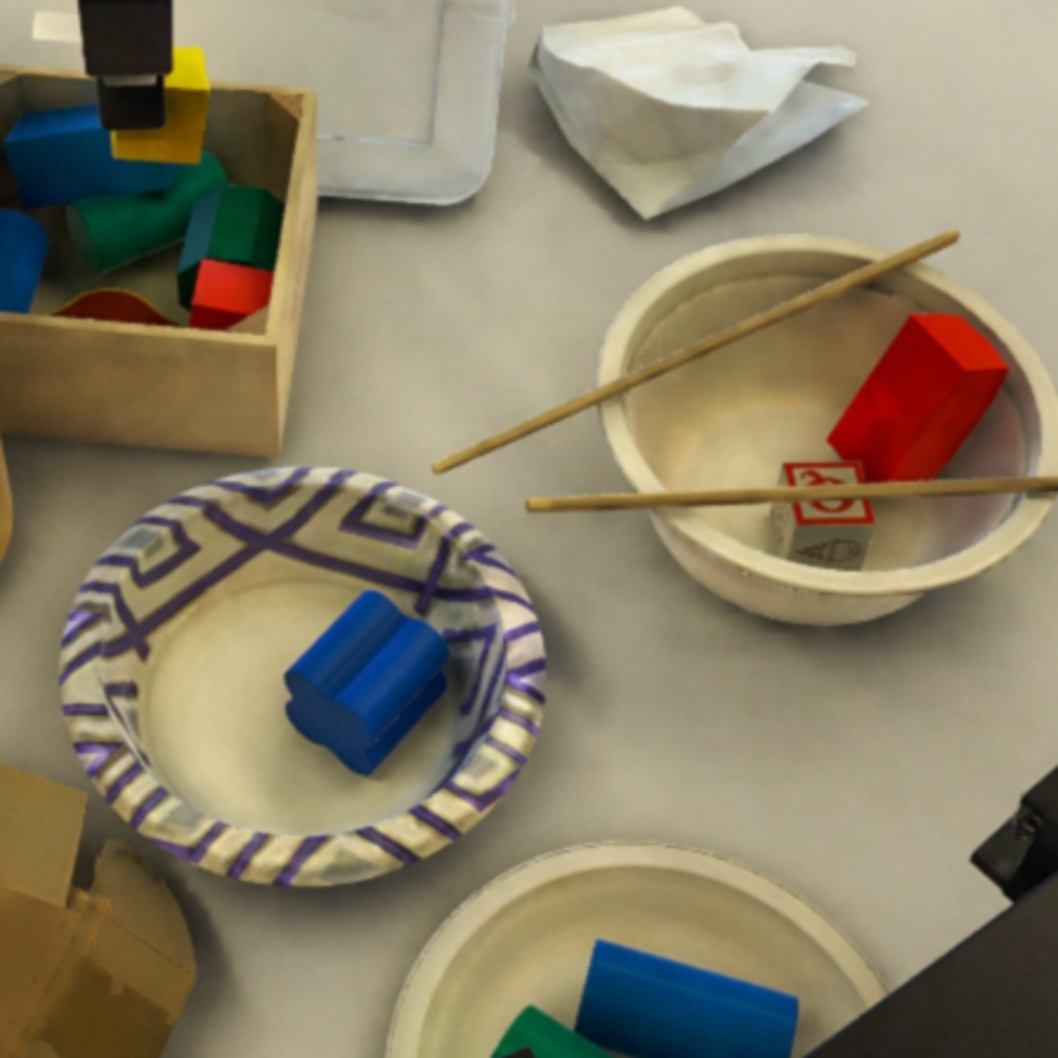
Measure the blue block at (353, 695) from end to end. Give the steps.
Real span: about 5.3 cm
Edges: (311, 742), (420, 621)
Span in the image = sqrt((420 - 311)^2 + (742 - 621)^2) = 163 px
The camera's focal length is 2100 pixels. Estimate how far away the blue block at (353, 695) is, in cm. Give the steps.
Distance from the camera = focal length * real span / span in the image = 2100 * 5.3 / 163 = 68.3 cm
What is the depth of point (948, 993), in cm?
47.0
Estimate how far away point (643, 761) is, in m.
0.672
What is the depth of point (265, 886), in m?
0.640
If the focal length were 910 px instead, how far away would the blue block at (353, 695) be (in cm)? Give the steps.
Distance from the camera = focal length * real span / span in the image = 910 * 5.3 / 163 = 29.6 cm
